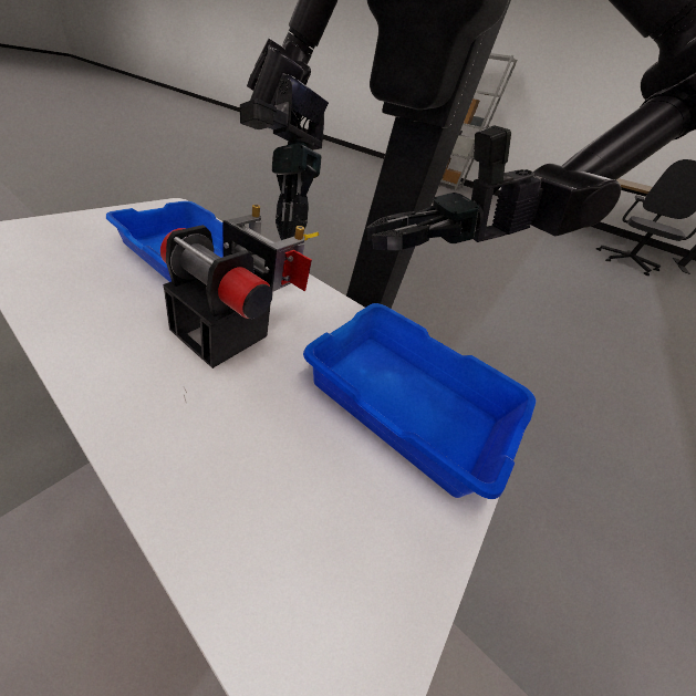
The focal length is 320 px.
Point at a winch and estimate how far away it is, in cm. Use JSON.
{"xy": [211, 292], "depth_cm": 46.8}
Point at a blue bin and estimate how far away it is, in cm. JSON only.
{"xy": [457, 421], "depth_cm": 54.6}
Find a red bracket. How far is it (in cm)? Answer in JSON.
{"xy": [301, 266], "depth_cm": 55.4}
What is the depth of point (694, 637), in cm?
98.7
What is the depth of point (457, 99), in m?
0.807
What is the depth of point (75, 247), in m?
0.782
